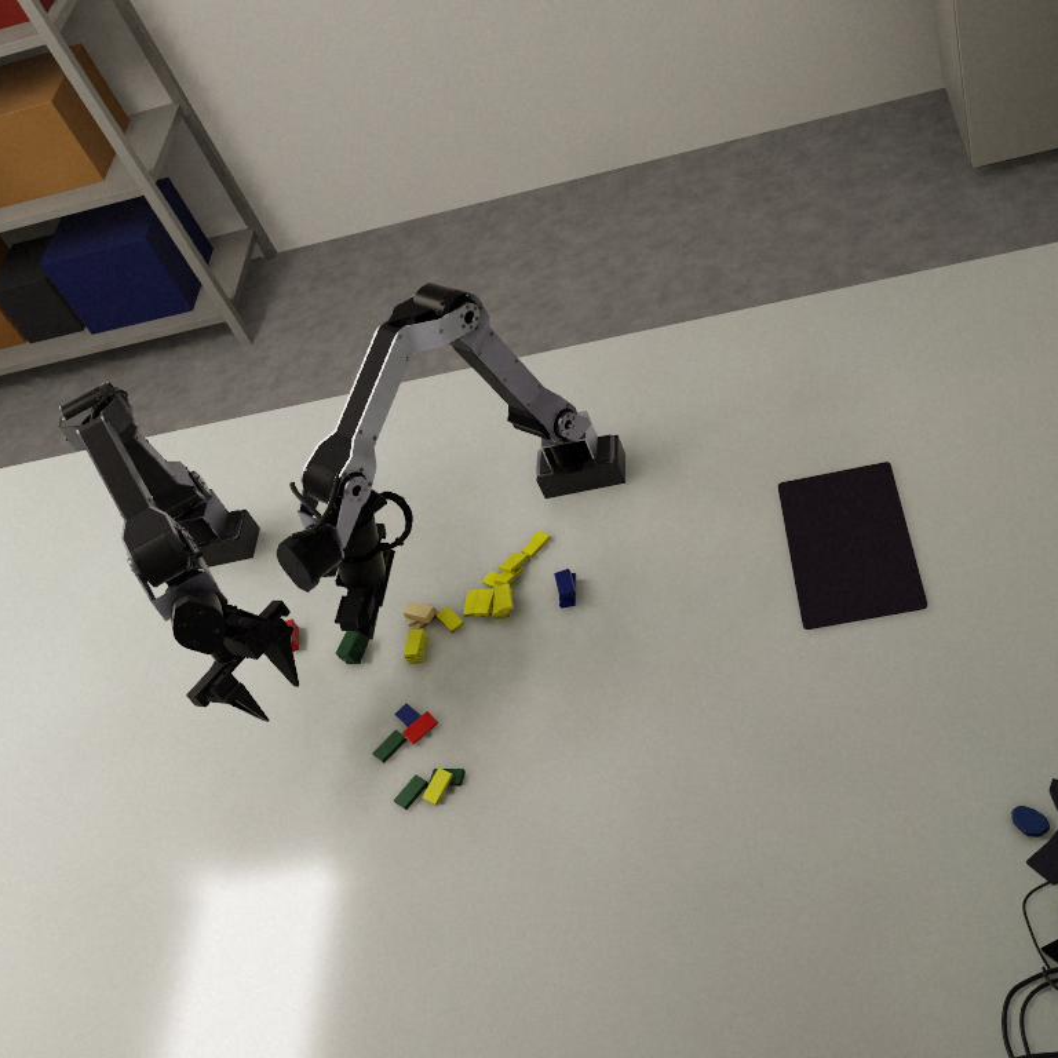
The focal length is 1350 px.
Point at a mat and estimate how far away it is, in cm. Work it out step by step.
Position in the image: (845, 571)
Endpoints: (790, 556), (909, 534)
Span in the image = sqrt((909 - 790)^2 + (556 - 534)^2) = 121 px
Real span ≈ 15.6 cm
Depth = focal length * real span / span in the image = 1350 * 15.6 / 121 = 174.0 cm
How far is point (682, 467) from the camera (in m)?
1.940
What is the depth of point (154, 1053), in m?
1.538
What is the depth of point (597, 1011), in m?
1.436
